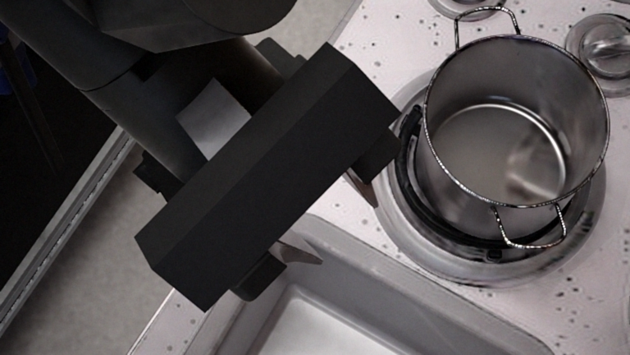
distance the pot near (519, 127) to pixel (48, 326): 0.650 m
the pot near (519, 127) distance from lens: 0.681 m
pixel (68, 212) depth from viewpoint: 1.035 m
range to pixel (203, 140): 0.421 m
pixel (299, 208) camera depth: 0.397 m
pixel (130, 304) to pixel (203, 140) straight line: 0.803 m
estimated depth of pixel (130, 304): 1.200 m
